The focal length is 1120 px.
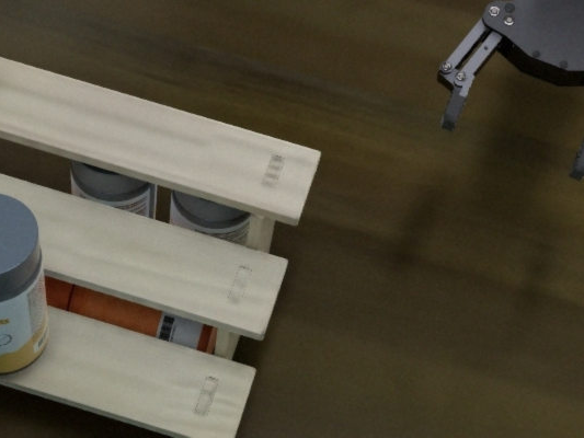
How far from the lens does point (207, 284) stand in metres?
0.650

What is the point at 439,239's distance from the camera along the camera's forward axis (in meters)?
0.794

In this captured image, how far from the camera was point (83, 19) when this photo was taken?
877mm

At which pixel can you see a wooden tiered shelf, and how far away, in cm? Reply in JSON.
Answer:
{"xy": [81, 113], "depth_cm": 66.2}

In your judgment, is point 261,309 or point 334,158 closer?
point 261,309

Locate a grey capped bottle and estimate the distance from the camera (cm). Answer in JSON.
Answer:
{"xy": [19, 338], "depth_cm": 61.3}

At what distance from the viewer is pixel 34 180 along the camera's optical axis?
2.557 feet

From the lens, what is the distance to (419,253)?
785 millimetres

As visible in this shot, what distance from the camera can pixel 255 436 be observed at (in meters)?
0.686

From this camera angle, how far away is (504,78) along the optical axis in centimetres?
89.9

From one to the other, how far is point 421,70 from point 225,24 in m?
0.160

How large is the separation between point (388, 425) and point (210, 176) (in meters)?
0.195

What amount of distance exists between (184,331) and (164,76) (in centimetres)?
25.6

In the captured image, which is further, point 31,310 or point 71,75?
point 71,75

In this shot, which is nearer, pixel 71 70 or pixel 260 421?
pixel 260 421

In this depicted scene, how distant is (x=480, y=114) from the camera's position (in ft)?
2.859

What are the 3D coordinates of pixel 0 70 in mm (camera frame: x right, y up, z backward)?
(-175, 89, -673)

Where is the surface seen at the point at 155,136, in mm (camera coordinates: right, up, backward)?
(-80, 49, -659)

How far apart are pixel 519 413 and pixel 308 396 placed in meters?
0.137
